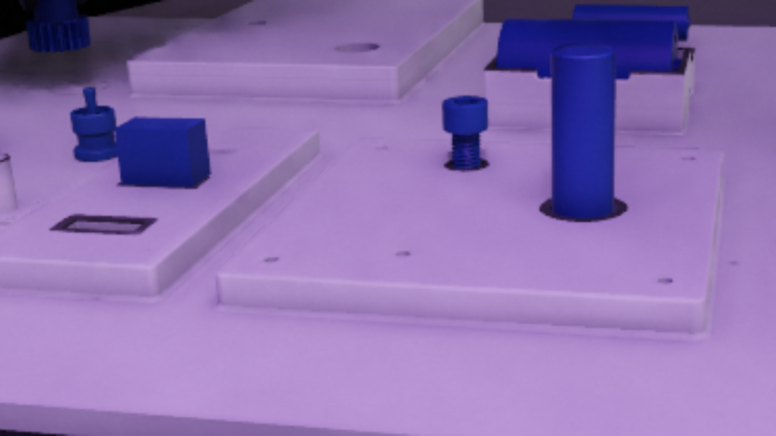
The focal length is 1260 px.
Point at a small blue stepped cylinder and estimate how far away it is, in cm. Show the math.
Location: (98, 148)
Endpoints: (91, 87), (95, 161)
Span in pixels = √((95 − 91)² + (161 − 87)²) = 74 px
True span ≈ 2.3 cm
Distance from the camera = focal length × true span ÷ span in pixels = 1260 × 2.3 ÷ 74 = 39.2 cm
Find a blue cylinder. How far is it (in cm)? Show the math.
Location: (575, 82)
Endpoints: (584, 43), (584, 217)
Span in pixels = 217 − 43 = 174 px
True span ≈ 4.2 cm
Distance from the camera = focal length × true span ÷ span in pixels = 1260 × 4.2 ÷ 174 = 30.4 cm
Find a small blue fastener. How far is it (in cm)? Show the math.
Location: (463, 113)
Endpoints: (464, 96), (464, 167)
Span in pixels = 167 − 96 = 71 px
True span ≈ 2.0 cm
Distance from the camera = focal length × true span ÷ span in pixels = 1260 × 2.0 ÷ 71 = 35.5 cm
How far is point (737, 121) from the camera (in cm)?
42.3
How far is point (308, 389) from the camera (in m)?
0.248
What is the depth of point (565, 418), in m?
0.234
